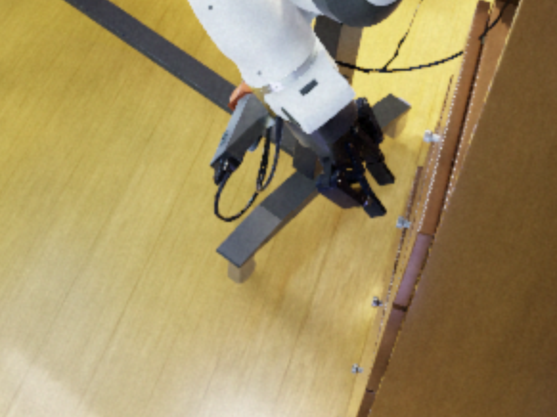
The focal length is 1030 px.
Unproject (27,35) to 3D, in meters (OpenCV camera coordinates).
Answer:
(-0.618, -0.429, 2.585)

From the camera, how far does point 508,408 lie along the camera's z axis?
1.113 metres

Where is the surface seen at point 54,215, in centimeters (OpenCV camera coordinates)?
(-48.0, 1.3, 226.3)

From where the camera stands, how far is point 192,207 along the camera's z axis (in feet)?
7.575

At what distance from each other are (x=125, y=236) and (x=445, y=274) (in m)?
1.369

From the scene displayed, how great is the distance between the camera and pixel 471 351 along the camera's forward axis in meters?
1.049

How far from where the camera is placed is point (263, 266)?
2230 millimetres

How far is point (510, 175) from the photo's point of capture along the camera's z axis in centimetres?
83.8

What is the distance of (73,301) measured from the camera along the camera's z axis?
84.16 inches

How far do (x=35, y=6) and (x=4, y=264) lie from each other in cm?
78.9

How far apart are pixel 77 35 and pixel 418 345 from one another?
5.772 feet

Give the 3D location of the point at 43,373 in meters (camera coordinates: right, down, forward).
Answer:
(-0.450, 0.317, 2.034)

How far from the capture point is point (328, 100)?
1.011 metres

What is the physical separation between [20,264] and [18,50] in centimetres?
63.2

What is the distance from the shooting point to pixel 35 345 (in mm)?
2070

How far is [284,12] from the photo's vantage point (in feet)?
3.308

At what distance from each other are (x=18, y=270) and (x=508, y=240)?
147.0 centimetres

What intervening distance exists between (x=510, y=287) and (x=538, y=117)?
22.4 cm
